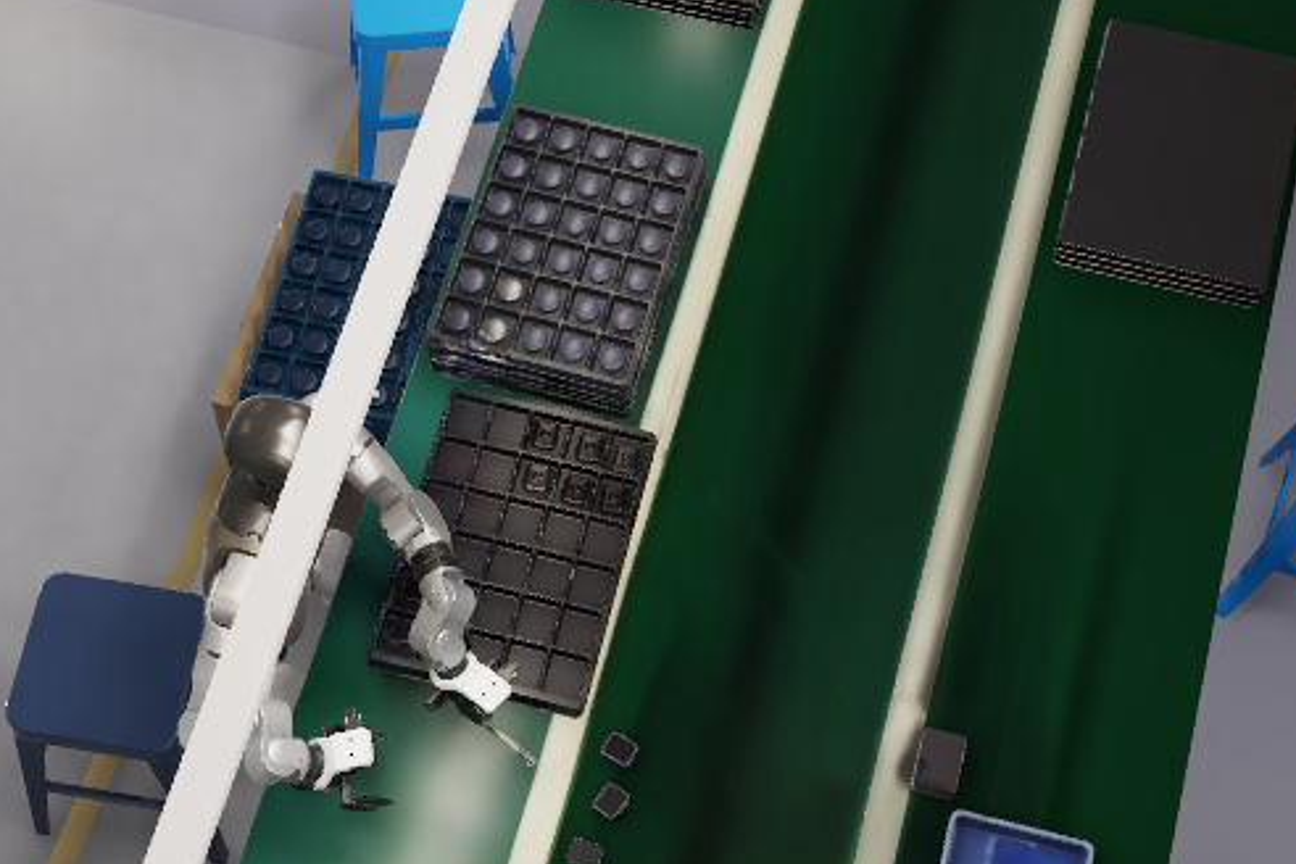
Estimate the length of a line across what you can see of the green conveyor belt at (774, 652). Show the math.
Actual size ≈ 40.0 cm
Edge pixels: (621, 608), (892, 687)
Size in pixels = √((892 - 621)² + (687 - 608)²) = 282 px
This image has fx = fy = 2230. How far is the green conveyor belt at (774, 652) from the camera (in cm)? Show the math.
Distance = focal length × actual size / size in pixels = 2230 × 40.0 / 282 = 316.3 cm
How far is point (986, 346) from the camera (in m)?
3.37
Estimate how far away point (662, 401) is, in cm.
334.7
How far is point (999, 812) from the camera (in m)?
3.08
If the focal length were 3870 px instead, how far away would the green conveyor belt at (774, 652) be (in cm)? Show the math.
Distance = focal length × actual size / size in pixels = 3870 × 40.0 / 282 = 548.9 cm
